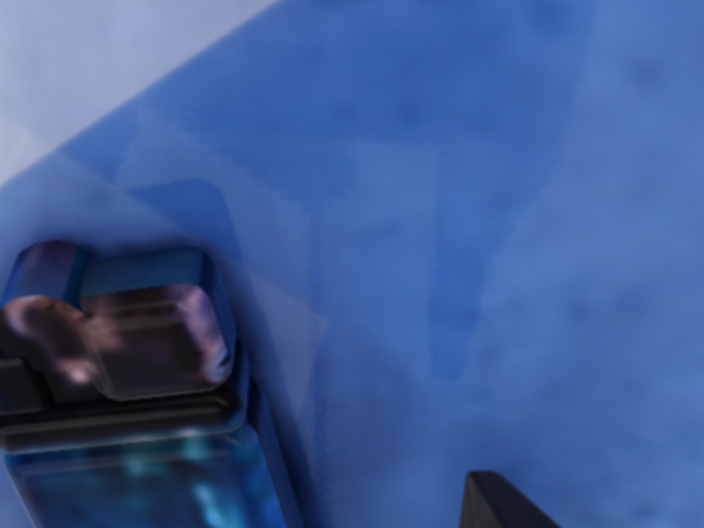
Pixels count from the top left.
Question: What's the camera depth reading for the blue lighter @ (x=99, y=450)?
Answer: 0.115 m

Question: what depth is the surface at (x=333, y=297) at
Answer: 0.116 m

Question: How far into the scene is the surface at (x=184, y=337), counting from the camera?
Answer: 0.105 m

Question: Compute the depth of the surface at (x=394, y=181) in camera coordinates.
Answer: 0.107 m

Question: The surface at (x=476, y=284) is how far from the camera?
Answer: 0.115 m

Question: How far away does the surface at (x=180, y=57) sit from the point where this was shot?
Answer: 0.098 m

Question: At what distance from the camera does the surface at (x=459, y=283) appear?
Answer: 0.115 m

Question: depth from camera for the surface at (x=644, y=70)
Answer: 0.100 m

